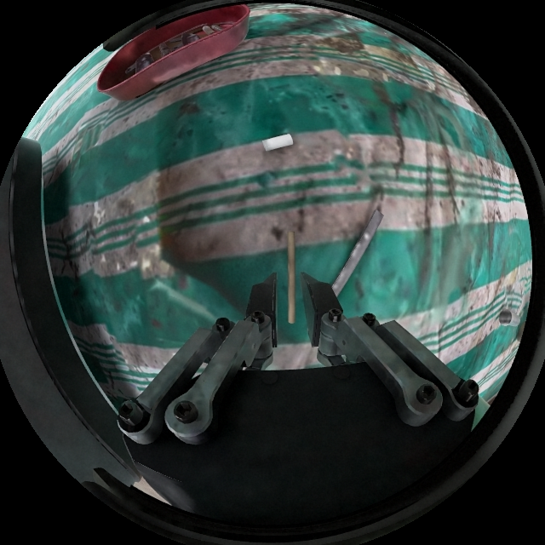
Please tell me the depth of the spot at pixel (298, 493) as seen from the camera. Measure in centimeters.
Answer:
Looks like 1.9 cm.
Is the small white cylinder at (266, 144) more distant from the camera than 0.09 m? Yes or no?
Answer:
Yes.
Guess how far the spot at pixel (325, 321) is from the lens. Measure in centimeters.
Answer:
7.0 cm, roughly.
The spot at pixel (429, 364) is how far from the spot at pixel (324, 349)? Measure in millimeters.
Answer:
43 mm
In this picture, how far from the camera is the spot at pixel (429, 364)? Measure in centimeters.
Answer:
3.6 cm.
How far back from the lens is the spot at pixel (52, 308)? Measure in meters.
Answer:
About 0.103 m from the camera.
